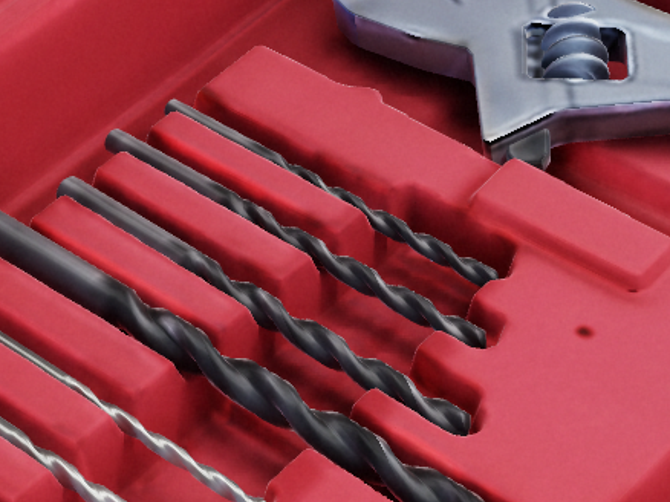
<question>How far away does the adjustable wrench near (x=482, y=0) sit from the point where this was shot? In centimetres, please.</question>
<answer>That's 41.7 cm.</answer>
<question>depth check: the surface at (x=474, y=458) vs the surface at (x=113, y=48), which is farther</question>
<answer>It's the surface at (x=113, y=48).</answer>
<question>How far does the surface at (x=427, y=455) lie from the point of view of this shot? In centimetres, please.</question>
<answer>Approximately 34.5 cm.</answer>
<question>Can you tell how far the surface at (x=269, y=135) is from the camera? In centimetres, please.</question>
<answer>39.8 cm or so.</answer>
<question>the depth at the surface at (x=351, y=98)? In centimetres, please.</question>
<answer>Estimated at 40.2 cm.</answer>
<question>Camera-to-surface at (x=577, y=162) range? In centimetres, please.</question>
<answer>Roughly 40.5 cm.</answer>
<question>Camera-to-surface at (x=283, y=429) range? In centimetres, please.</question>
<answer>It's roughly 36.4 cm from the lens.</answer>
